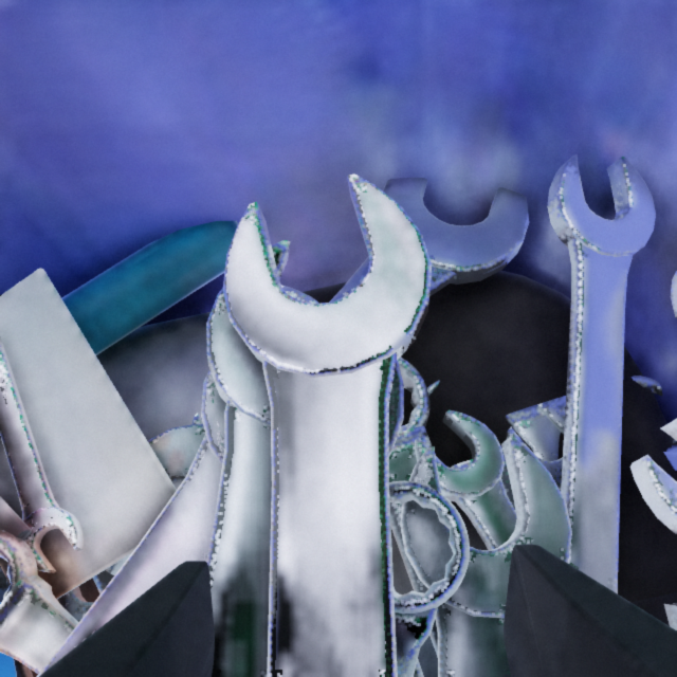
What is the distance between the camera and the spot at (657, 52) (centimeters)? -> 12.1 centimeters
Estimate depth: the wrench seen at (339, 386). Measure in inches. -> 3.6 inches
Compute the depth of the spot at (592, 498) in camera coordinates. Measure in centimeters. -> 11.5 centimeters
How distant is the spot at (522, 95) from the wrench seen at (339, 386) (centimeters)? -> 9.1 centimeters
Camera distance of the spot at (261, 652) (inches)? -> 3.4 inches
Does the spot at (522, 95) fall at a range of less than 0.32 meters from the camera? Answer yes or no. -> yes
